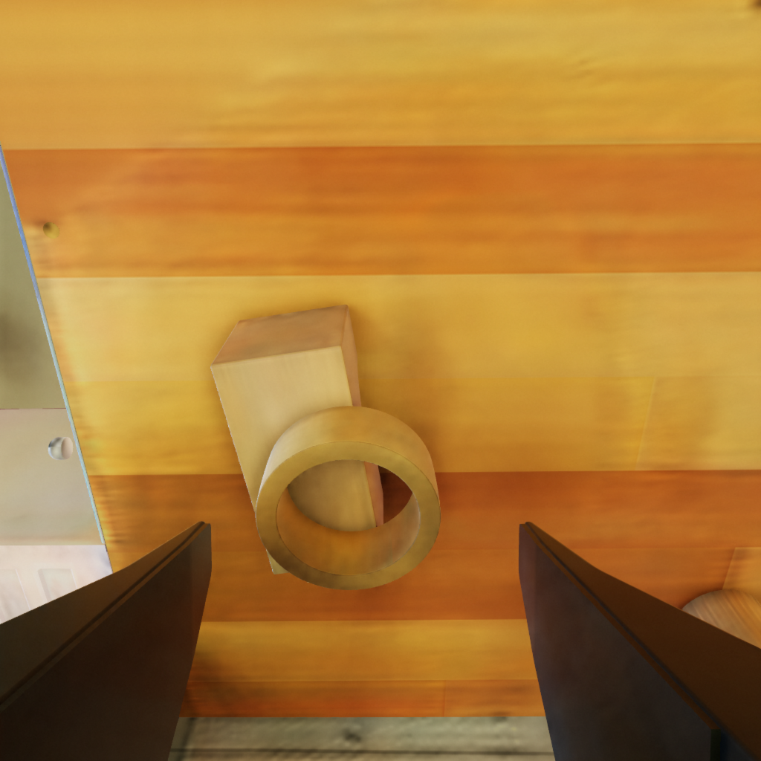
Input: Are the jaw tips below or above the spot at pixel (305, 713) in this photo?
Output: Above
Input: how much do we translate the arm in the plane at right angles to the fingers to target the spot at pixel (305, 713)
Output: Left: 2.5 centimeters; down: 9.3 centimeters
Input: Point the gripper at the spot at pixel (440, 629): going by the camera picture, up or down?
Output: Down
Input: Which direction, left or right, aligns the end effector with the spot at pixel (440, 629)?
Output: Right
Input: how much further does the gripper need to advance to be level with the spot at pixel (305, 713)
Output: 8.4 centimeters
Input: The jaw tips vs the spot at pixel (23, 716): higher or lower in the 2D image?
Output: Higher
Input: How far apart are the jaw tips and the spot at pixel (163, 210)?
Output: 9.3 centimeters
